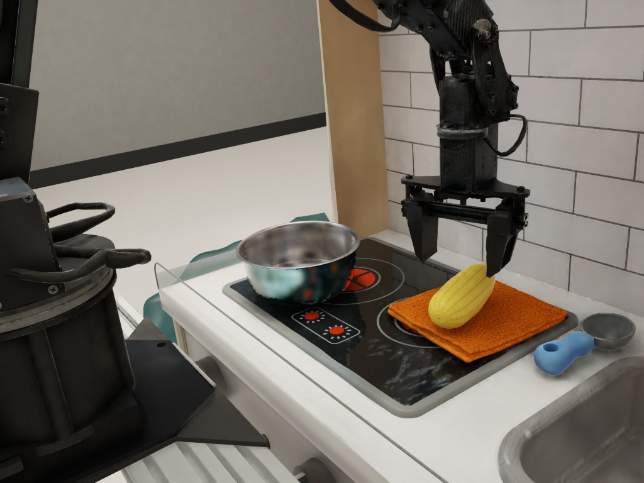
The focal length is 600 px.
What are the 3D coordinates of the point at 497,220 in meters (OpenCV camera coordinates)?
(0.125, -0.015, 0.430)

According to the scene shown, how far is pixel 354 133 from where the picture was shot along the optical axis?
661 millimetres

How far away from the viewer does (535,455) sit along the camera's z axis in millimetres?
368

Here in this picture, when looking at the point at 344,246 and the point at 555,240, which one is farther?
the point at 344,246

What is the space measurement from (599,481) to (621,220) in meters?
0.20

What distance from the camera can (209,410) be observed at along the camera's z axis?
327 mm

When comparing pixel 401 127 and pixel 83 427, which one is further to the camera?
pixel 401 127

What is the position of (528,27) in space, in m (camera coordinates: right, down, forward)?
(0.170, -0.176, 0.496)

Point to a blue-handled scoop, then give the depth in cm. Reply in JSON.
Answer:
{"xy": [612, 325], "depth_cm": 45.6}

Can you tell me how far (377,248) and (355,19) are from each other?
1.103ft

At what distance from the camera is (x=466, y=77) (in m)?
0.42

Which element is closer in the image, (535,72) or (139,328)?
(139,328)

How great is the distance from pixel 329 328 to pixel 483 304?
0.13 meters

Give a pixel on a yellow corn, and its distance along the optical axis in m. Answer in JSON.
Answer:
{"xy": [450, 300], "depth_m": 0.455}

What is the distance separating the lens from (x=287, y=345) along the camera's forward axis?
492 mm

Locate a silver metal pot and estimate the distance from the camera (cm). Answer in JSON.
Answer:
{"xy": [304, 260], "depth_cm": 62.3}

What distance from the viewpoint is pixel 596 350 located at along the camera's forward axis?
1.462 ft

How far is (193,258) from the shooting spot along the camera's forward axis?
213.3 centimetres

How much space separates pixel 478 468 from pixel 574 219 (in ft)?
0.83

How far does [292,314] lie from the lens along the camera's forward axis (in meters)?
0.53
